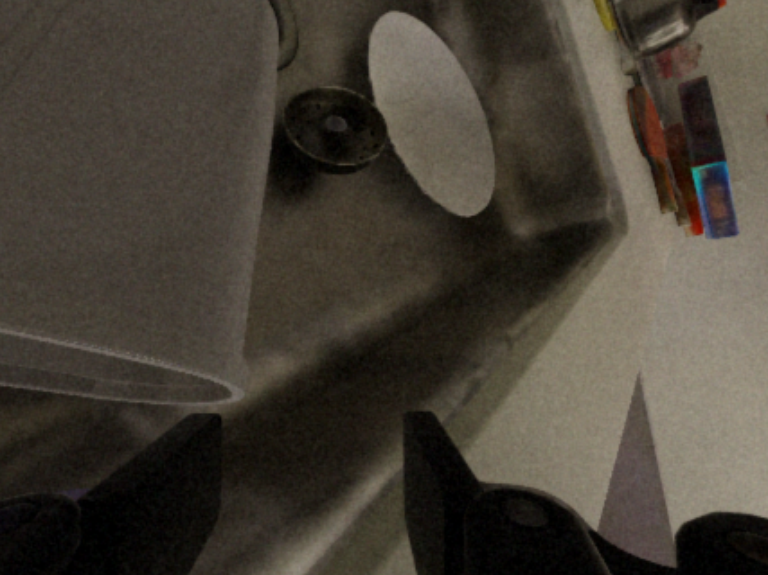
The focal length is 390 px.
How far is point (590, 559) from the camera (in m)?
0.033
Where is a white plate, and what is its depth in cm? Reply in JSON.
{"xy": [423, 99], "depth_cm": 45.9}
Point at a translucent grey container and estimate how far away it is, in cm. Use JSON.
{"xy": [24, 155], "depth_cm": 9.8}
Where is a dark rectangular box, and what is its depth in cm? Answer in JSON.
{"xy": [698, 144], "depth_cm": 96.1}
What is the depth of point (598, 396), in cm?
24.7
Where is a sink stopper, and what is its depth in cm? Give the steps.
Pixel: (337, 150)
Edge pixels: (284, 129), (388, 129)
Apparent size = 388 − 284 = 104 px
True size ≈ 7.9 cm
Depth = focal length × true size ÷ apparent size = 390 × 7.9 ÷ 104 = 29.6 cm
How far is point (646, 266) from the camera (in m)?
0.481
